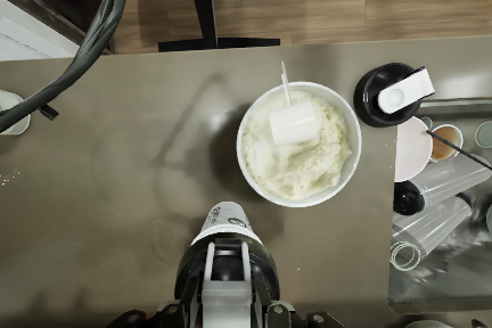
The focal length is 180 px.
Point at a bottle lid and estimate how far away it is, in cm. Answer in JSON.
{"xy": [384, 95], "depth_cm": 25.5}
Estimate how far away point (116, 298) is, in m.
0.346
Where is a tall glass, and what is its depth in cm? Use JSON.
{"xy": [488, 139], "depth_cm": 46.8}
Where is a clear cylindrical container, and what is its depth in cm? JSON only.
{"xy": [423, 194], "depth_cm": 41.7}
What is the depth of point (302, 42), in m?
1.160
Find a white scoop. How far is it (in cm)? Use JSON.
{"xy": [298, 124], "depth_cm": 20.2}
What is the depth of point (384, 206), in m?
0.324
